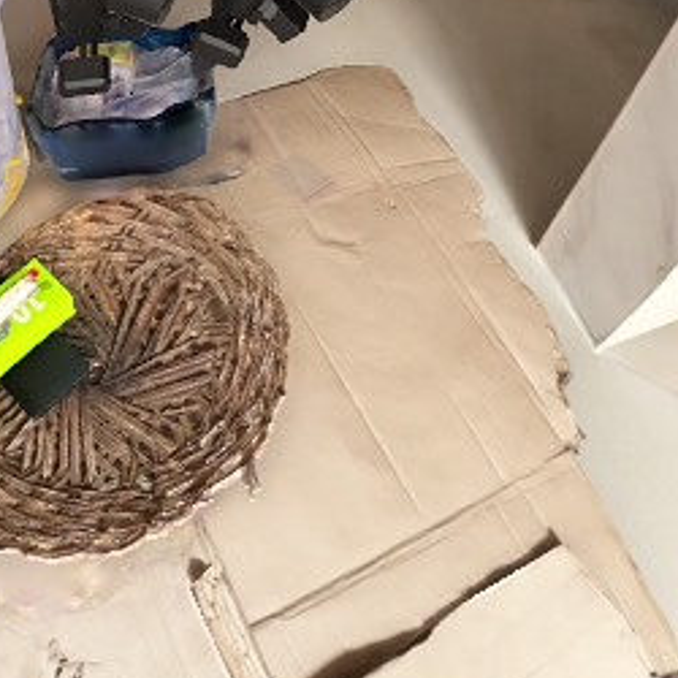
true distance the black phone at pixel (50, 381) to the spot at pixel (549, 359) ... 0.543 metres
closer: the black phone at pixel (50, 381) or the spot at pixel (549, 359) ... the black phone at pixel (50, 381)
the round woven wicker mat at pixel (210, 367) z-depth ... 0.631 metres
point-to-point distance the spot at pixel (315, 375)–the round woven wicker mat at pixel (210, 367) ... 0.110 metres
measured depth of the spot at pixel (362, 500) ... 0.603 metres
the spot at pixel (562, 39) vs the spot at pixel (229, 223) nearer ... the spot at pixel (229, 223)
further back: the spot at pixel (400, 475) or the spot at pixel (492, 177) ... the spot at pixel (492, 177)
